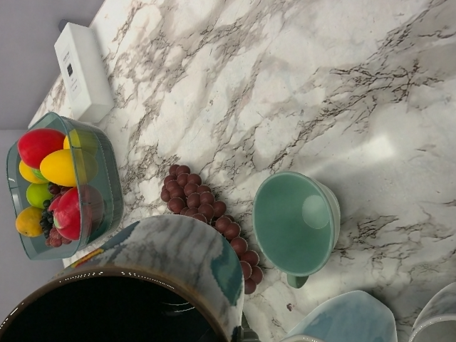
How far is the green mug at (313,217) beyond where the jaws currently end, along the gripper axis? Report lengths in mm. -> 205
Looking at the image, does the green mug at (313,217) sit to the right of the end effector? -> yes
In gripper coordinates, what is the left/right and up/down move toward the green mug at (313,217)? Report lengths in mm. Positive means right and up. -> (69, -108)
